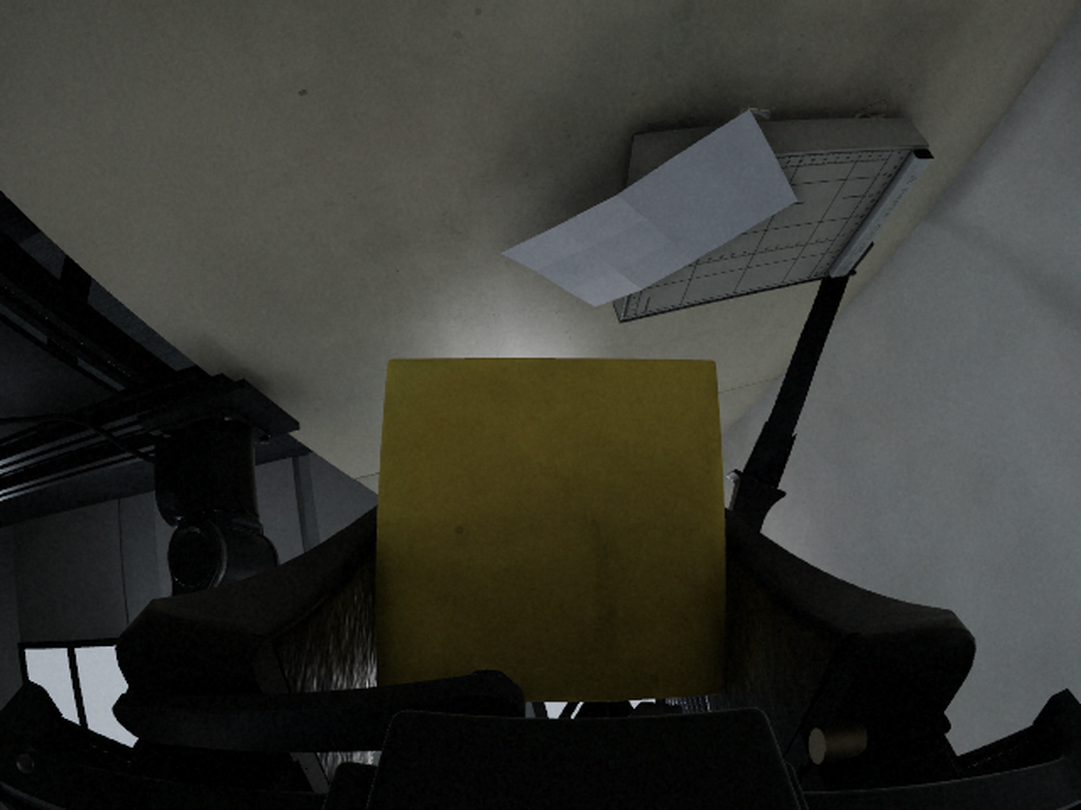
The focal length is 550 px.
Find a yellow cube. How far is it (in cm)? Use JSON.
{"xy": [620, 510], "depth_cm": 8.9}
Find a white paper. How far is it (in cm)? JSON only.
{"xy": [613, 253], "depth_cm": 34.2}
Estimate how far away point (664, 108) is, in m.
0.274
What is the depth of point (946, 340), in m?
0.473
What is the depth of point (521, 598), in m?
0.086
